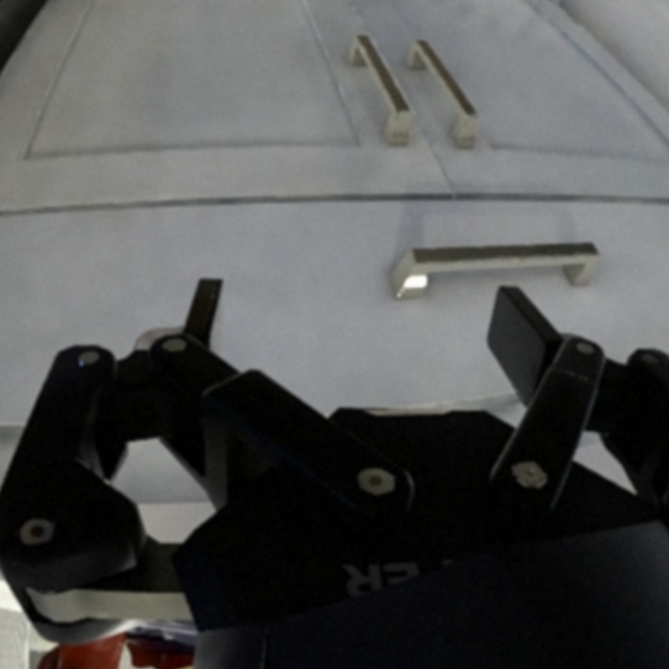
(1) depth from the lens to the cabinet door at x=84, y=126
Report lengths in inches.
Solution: 14.8in
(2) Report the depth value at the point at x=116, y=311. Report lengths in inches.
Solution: 11.0in
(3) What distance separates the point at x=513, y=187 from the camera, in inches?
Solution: 15.6in
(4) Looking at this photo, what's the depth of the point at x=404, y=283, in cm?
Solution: 30.4cm
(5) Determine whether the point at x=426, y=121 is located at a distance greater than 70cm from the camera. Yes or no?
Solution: No
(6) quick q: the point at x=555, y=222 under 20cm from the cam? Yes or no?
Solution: No
